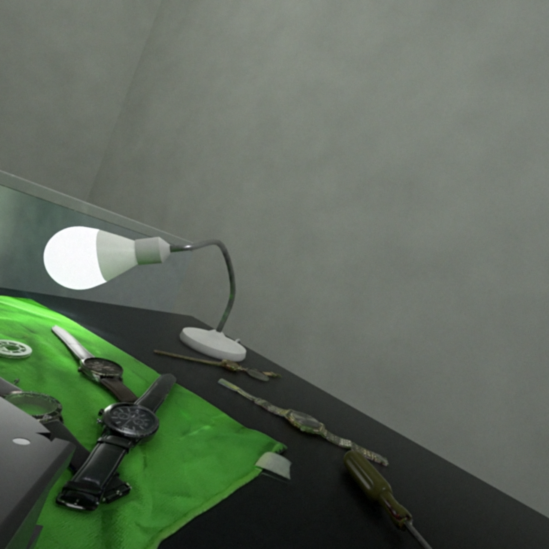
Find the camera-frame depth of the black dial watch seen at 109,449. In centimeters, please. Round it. 25 centimeters.
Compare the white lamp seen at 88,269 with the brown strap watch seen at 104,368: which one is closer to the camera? The brown strap watch.
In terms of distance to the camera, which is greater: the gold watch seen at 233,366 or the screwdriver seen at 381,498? The gold watch.
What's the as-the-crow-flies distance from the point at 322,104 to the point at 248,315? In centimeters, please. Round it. 81 centimeters.
